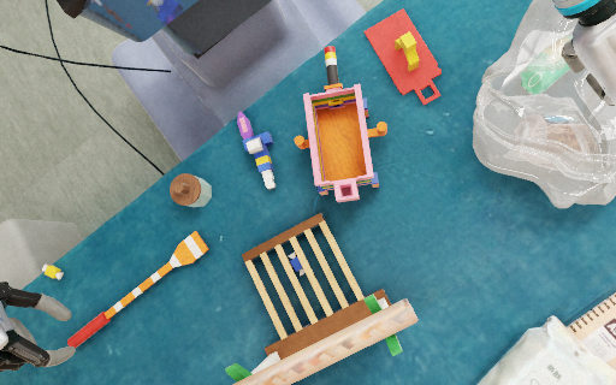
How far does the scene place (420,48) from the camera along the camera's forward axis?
0.719m

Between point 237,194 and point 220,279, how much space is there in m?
0.141

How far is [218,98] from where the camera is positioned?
3.161 ft

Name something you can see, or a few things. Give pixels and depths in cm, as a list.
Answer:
- multicoloured wooden toy (337, 150): 68.5 cm
- brown wooden lid (183, 189): 68.4 cm
- tan rod (284, 369): 51.1 cm
- jar (207, 189): 73.8 cm
- brown slatted rack (276, 349): 68.4 cm
- red slab (390, 48): 72.7 cm

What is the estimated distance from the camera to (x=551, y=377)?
0.575 meters

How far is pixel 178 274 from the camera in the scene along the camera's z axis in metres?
0.749

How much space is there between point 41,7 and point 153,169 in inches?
31.54

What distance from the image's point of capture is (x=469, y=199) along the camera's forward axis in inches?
26.97

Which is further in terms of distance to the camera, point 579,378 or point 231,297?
point 231,297

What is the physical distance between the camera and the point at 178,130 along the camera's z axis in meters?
1.196

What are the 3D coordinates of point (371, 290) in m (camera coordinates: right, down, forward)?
(0.096, 0.149, 0.694)

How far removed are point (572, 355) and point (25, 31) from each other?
2.003m

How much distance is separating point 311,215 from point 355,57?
0.877ft

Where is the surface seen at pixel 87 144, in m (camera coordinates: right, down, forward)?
(-0.794, -0.171, 1.641)

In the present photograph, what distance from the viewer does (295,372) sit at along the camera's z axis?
508 mm

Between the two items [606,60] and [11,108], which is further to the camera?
[11,108]

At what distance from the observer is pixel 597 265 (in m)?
0.646

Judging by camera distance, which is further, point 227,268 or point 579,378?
point 227,268
